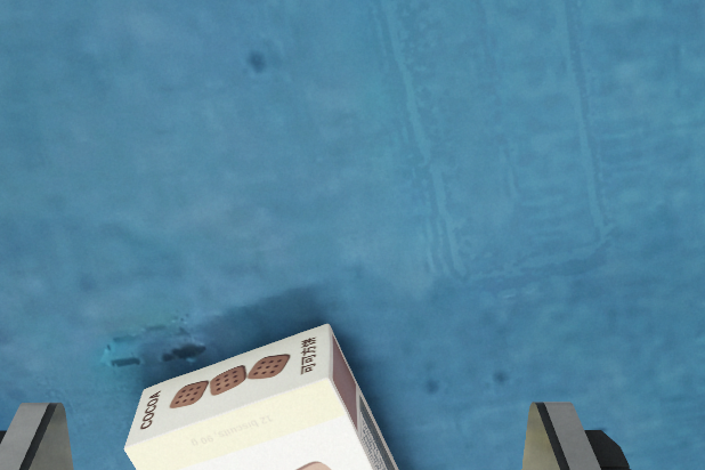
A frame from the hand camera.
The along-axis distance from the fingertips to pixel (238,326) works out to 9.6 inches.
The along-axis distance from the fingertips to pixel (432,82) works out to 9.5 inches.
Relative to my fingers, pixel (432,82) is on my right.
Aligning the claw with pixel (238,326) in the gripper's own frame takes 1.3 inches left and 4.5 inches down.
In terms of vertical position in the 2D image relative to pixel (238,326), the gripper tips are further down.
